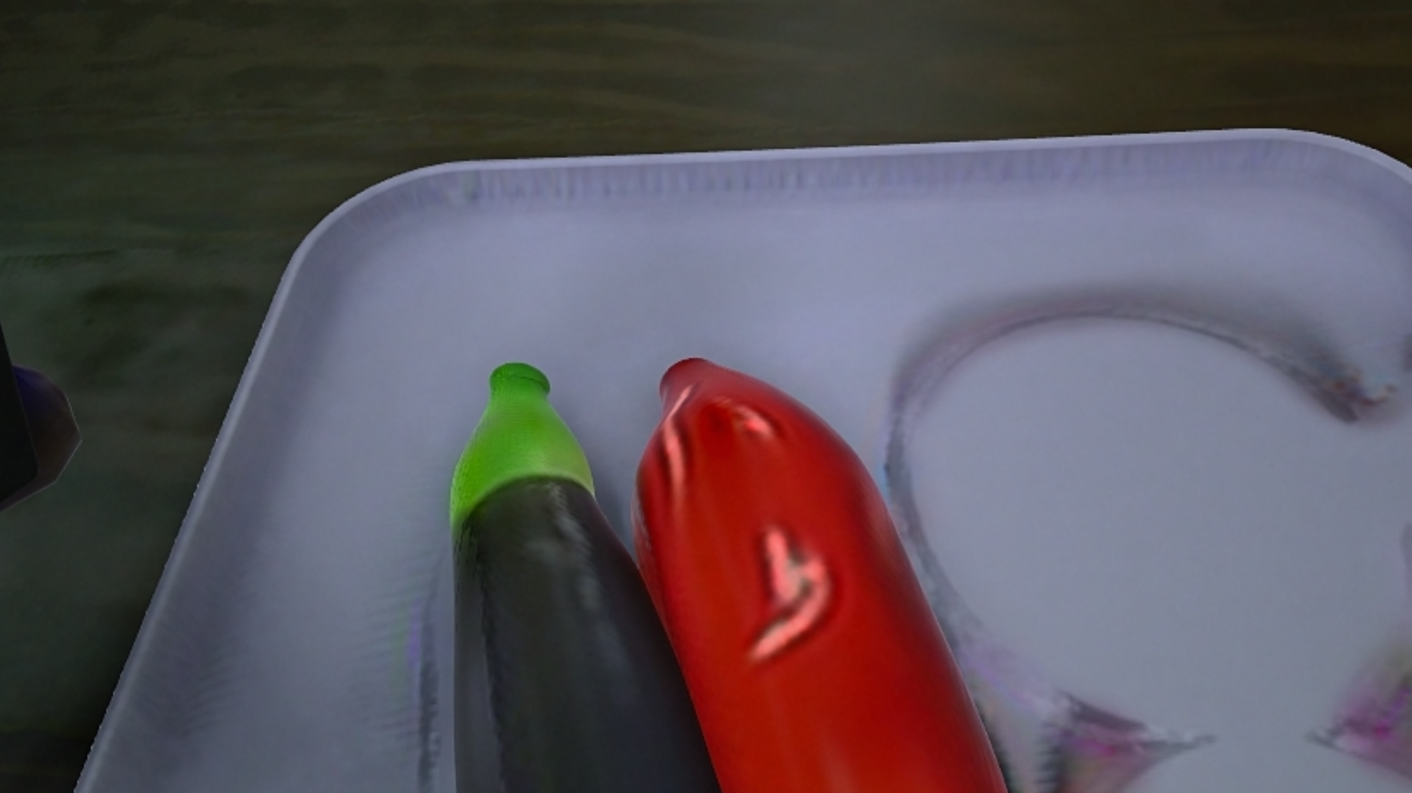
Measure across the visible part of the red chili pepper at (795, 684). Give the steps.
Real span ≈ 3.6 cm
Edges: (699, 719), (942, 631)
Span in the image = √((942 − 699)² + (719 − 631)²) = 258 px
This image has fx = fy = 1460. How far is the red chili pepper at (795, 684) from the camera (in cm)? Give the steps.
Depth = focal length × real span ÷ span in the image = 1460 × 3.6 ÷ 258 = 20.4 cm
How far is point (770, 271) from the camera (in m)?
0.289
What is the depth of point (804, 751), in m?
0.184
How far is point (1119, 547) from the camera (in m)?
0.236
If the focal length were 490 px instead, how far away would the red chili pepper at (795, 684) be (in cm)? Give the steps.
Depth = focal length × real span ÷ span in the image = 490 × 3.6 ÷ 258 = 6.8 cm
